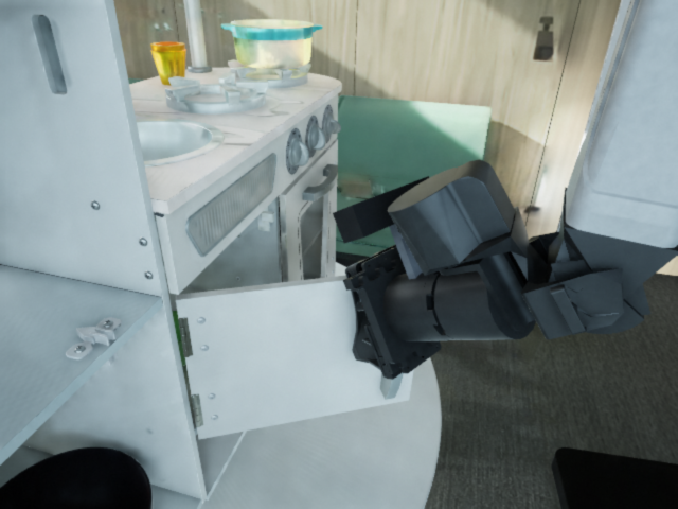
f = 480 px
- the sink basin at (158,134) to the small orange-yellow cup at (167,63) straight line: 0.218 m
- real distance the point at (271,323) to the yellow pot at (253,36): 0.465 m
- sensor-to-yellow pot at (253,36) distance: 0.702 m
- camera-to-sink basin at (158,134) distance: 0.558 m
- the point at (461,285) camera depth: 0.327 m
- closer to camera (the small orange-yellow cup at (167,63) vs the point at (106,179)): the point at (106,179)
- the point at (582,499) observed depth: 0.597 m
